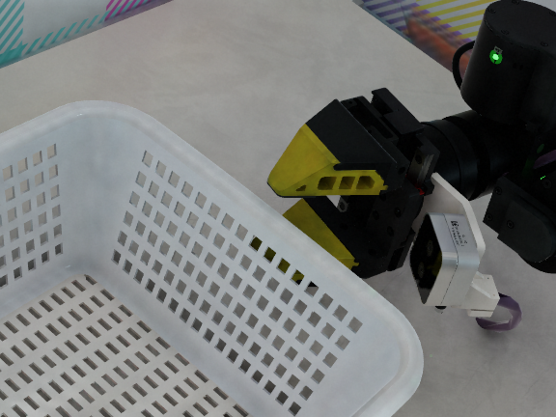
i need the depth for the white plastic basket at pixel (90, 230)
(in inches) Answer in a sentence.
The white plastic basket at pixel (90, 230) appears at a camera distance of 29.2 in.

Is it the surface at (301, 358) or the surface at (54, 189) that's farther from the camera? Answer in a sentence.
Comparing how far the surface at (301, 358) and the surface at (54, 189) are from the camera, the farther is the surface at (54, 189).

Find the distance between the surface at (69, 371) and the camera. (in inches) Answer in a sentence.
The camera is separated from the surface at (69, 371) by 27.4 in.

